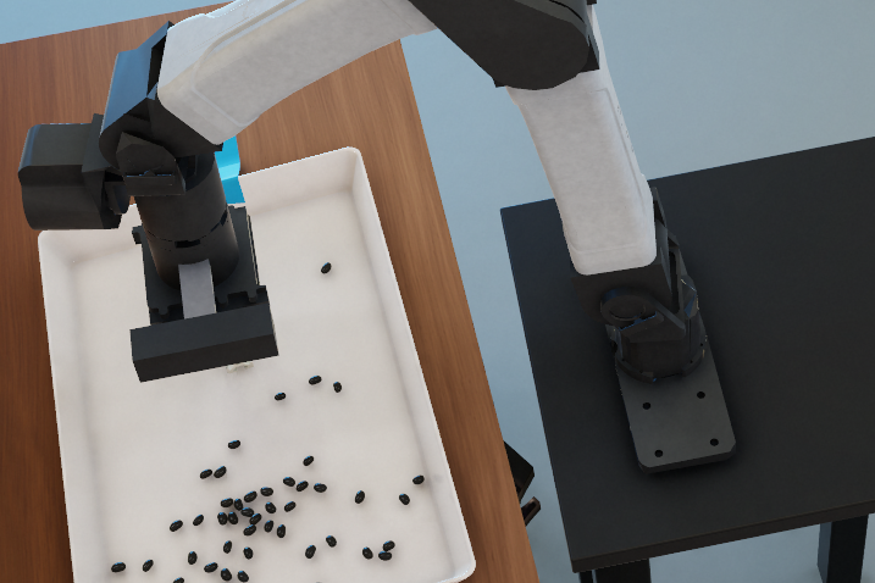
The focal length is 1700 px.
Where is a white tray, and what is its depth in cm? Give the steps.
Pixel: (117, 471)
Edge pixels: (61, 463), (419, 362)
Apparent span = √((419 - 61)² + (463 - 362)²) = 372 px
Actual span ≈ 26.5 cm
Distance from the camera = focal length × actual span / apparent span = 1700 × 26.5 / 372 = 121.1 cm
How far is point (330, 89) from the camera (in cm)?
145.9
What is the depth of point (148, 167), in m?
1.03
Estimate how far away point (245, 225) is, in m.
1.18
